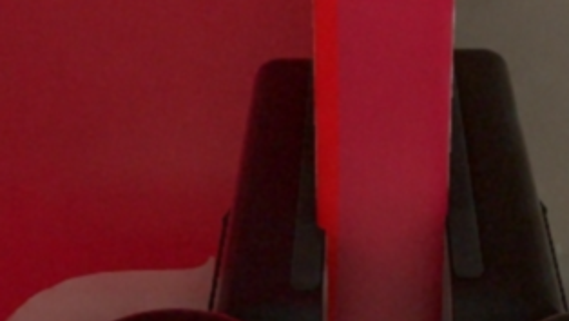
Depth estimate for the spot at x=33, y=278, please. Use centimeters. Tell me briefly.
The spot at x=33, y=278 has a depth from the camera of 17 cm.
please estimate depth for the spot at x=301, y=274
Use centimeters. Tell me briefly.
The spot at x=301, y=274 is at a depth of 8 cm.
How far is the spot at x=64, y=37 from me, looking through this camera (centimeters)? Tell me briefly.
In this image, the depth of the spot at x=64, y=37 is roughly 15 cm.
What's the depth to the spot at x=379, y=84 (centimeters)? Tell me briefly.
The distance from the camera to the spot at x=379, y=84 is 8 cm.
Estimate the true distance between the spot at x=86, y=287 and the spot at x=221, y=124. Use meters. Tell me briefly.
distance from the spot at x=86, y=287 to the spot at x=221, y=124 is roughly 0.08 m
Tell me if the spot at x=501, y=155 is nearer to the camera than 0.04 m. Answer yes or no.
no
